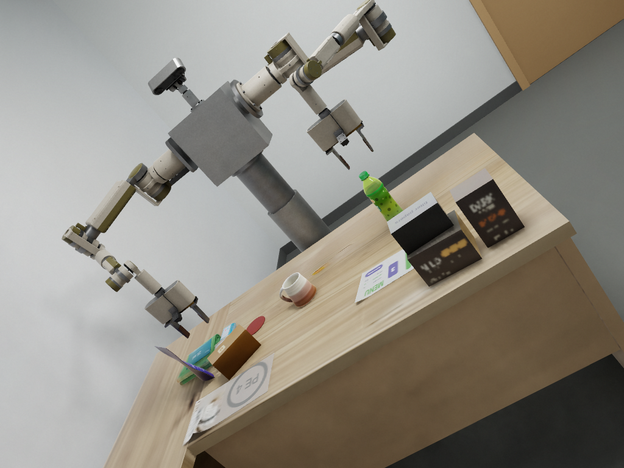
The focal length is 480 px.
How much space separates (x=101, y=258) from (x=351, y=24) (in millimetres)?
1146

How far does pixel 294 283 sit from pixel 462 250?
597mm

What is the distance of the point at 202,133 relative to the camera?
1795 millimetres

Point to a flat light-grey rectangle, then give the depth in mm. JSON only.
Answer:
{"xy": [231, 390], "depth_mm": 1475}

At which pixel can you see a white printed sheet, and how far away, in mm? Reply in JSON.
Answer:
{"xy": [389, 269], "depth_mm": 1400}

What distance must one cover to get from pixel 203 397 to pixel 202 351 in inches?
9.15

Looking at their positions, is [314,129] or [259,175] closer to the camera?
[314,129]

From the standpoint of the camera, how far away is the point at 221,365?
4.999ft

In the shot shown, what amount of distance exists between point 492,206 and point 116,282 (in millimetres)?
1132

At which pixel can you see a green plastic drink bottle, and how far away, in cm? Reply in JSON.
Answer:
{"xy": [378, 193], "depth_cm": 152.9}

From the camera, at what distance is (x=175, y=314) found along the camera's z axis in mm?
1602

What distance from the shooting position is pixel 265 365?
4.774 feet

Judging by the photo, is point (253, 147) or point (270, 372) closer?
point (270, 372)

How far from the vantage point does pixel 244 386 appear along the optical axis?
56.70 inches

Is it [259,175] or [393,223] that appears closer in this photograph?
[393,223]

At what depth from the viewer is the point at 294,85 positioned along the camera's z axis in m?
1.408

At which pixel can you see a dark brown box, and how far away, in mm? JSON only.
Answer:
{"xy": [482, 198], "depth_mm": 1114}

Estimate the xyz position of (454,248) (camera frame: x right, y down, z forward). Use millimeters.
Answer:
(339, 36, 1151)

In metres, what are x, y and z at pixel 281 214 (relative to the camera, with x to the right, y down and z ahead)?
(-0.123, -0.077, 1.937)

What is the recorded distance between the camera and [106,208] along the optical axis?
6.009ft

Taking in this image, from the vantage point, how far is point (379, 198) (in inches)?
60.40
